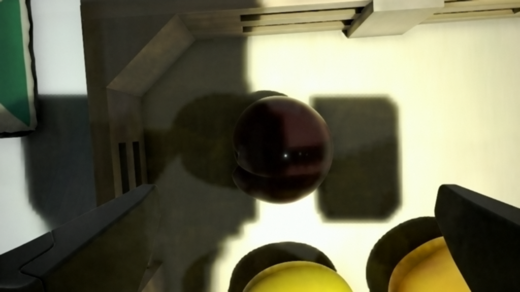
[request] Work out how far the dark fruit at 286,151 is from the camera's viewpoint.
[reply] 16.2 centimetres
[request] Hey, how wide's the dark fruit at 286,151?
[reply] 4.6 centimetres
